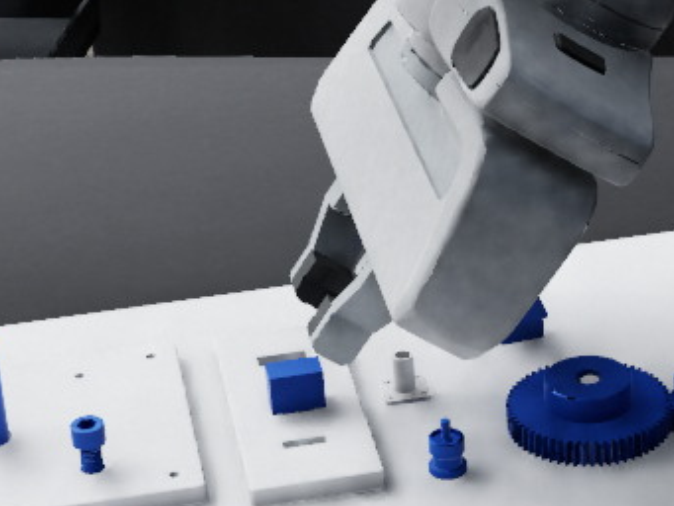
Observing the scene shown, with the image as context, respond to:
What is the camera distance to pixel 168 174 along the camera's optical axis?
1.174 meters

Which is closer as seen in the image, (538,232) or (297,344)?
(538,232)

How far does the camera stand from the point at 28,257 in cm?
110.7

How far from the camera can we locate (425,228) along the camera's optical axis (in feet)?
2.744

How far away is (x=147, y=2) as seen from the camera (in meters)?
2.104

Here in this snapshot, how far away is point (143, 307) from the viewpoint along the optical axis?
3.428ft

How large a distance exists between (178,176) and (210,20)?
94.5 cm

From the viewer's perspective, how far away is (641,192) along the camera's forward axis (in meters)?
1.121

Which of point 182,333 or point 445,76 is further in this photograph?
point 182,333

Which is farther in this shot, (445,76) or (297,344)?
(297,344)

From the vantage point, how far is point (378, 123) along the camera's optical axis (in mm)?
916

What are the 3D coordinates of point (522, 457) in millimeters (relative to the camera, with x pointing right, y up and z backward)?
(69, -76, -919)

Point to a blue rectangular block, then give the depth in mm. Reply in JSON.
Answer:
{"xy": [291, 382], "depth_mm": 937}

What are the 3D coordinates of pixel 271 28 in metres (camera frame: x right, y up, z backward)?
(-0.056, 0.191, -2.097)

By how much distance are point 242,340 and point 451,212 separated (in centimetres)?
20.4

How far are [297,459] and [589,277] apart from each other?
187 mm

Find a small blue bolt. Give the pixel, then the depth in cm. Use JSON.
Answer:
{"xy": [91, 429], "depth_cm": 90.7}

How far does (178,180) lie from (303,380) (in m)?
0.252

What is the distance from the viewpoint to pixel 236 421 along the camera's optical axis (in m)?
0.941
